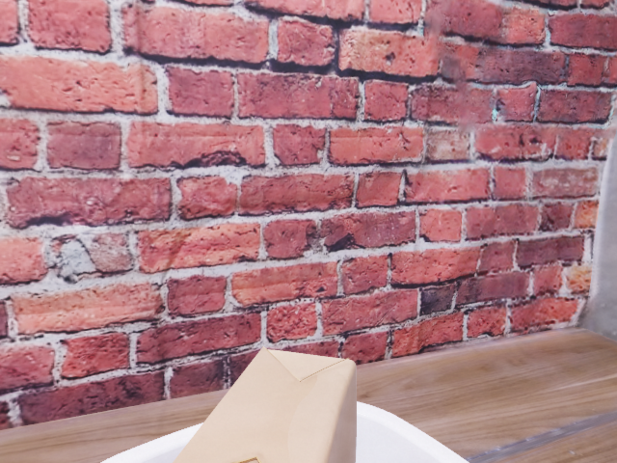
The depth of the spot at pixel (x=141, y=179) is 58.7 cm.
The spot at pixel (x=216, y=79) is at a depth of 61.1 cm.
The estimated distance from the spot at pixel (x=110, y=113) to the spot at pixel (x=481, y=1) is 61.2 cm.
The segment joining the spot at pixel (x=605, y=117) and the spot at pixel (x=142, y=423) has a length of 99.4 cm.
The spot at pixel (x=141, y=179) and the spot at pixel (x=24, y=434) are 35.8 cm apart.
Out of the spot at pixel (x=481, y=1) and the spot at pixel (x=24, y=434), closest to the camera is the spot at pixel (x=24, y=434).
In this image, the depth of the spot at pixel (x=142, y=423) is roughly 61.6 cm.
